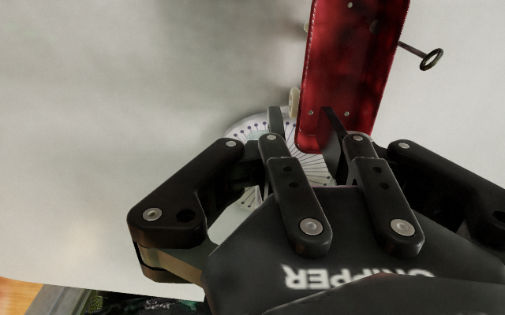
is the surface at (266, 119) on the gripper's right side
Answer yes or no.
Answer:
No
is the surface at (431, 10) on the gripper's right side
Answer yes or no.
Answer:
Yes
is the surface at (187, 38) on the gripper's right side
Answer yes or no.
Answer:
No
How far must you still advance to be level with the surface at (266, 119)?
Answer:
38 millimetres
If the end effector travels 30 millimetres straight along where it's pointed, does it stop short of the surface at (187, 38)? Answer yes or no.
Answer:
Yes
